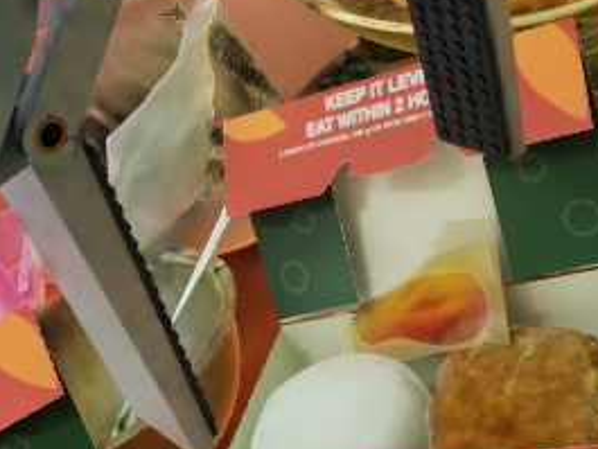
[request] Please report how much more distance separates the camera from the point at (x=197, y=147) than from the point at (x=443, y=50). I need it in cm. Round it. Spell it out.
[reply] Thirty-six centimetres
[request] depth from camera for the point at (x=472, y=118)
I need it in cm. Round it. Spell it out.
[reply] Twenty-six centimetres
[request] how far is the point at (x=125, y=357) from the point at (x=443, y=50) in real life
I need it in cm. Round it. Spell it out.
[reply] Ten centimetres
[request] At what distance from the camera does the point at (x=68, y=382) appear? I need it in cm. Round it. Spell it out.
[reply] Sixty-seven centimetres
